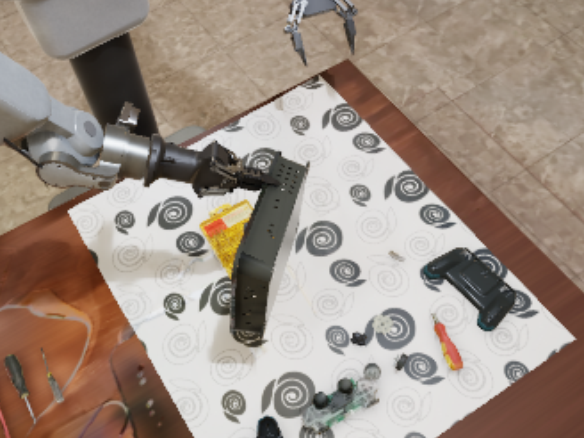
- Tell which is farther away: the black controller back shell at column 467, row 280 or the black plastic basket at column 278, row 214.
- the black controller back shell
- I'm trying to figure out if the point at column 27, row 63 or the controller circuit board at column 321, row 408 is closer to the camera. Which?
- the controller circuit board at column 321, row 408
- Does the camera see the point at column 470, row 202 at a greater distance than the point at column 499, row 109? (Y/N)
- N
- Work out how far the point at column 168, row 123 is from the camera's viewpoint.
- 226.8 cm
